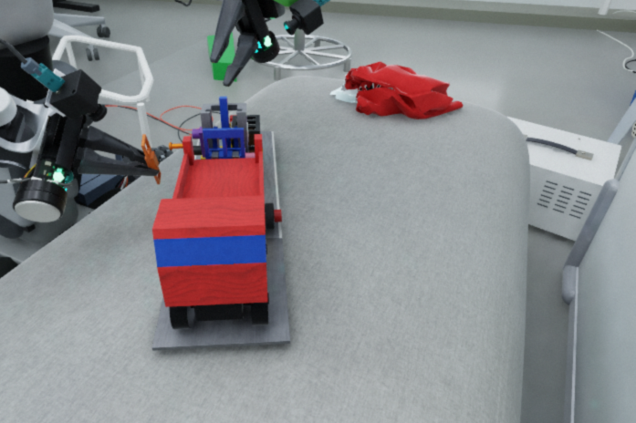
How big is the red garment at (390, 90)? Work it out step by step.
Actual size: about 19.9 cm
Edges: (343, 84), (452, 98)
Size in the image = sqrt((452 - 343)^2 + (98 - 84)^2) = 110 px
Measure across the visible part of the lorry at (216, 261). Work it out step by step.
Actual size: about 18.6 cm
Edges: (211, 159), (221, 347)
Size in the image = sqrt((221 - 211)^2 + (347 - 159)^2) = 188 px
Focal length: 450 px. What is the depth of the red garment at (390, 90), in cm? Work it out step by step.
Distance = focal length * actual size / size in the image = 450 * 19.9 / 110 = 81.4 cm
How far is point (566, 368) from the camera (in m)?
0.793
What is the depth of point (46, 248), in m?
0.533
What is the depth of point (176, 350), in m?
0.384
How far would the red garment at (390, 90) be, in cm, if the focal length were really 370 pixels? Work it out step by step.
Distance = focal length * actual size / size in the image = 370 * 19.9 / 110 = 66.9 cm
